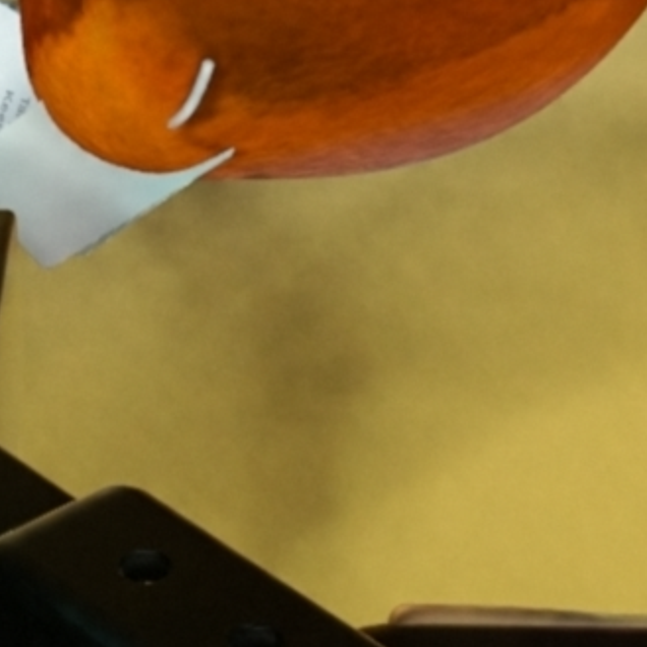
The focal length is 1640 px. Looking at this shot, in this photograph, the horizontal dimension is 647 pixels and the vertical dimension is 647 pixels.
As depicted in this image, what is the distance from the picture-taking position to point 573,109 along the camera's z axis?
0.771 ft

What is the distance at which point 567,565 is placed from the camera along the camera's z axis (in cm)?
25.5

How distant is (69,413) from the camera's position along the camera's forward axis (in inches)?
9.16

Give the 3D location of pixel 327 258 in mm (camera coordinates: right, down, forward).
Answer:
(0, -9, 234)

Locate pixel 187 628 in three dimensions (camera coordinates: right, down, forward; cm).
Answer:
(-0.7, 1.6, 8.8)

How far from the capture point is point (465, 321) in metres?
0.241

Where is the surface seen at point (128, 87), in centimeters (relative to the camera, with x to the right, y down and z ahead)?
(-2.0, -2.4, 16.5)

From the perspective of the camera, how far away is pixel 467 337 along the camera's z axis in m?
0.241

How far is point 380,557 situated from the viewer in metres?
0.248

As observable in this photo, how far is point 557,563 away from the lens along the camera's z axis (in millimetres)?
254

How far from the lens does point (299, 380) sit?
23.8cm

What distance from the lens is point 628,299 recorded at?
245 mm
